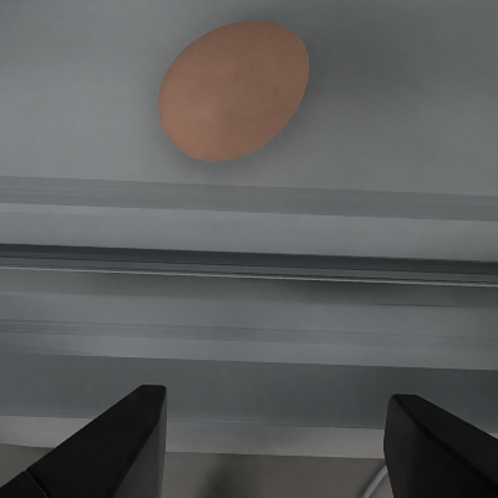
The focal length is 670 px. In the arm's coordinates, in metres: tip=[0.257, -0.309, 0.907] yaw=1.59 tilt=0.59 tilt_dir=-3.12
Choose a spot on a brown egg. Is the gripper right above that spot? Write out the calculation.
Brown egg: pixel (213, 82)
Where the gripper would land: (210, 460)
Offset right in the image ≈ -0.013 m
Offset up in the image ≈ 0.108 m
Image right, in the arm's axes = (cos(yaw), sin(yaw)) = (cos(1.59), sin(1.59)) = (-0.019, 1.000)
Image up, in the arm's axes = (-sin(yaw), cos(yaw)) = (-1.000, -0.019)
Move = offset right × image right + offset up × image up = -0.013 × (-0.019, 1.000) + 0.108 × (-1.000, -0.019) = (-0.108, -0.015) m
Goal = tip + move = (0.257, -0.309) + (-0.108, -0.015) = (0.149, -0.324) m
Length of the move = √((-0.108)² + (-0.015)²) = 0.109 m
Lined up (within 0.02 m)? 0.109 ≥ 0.02, so no
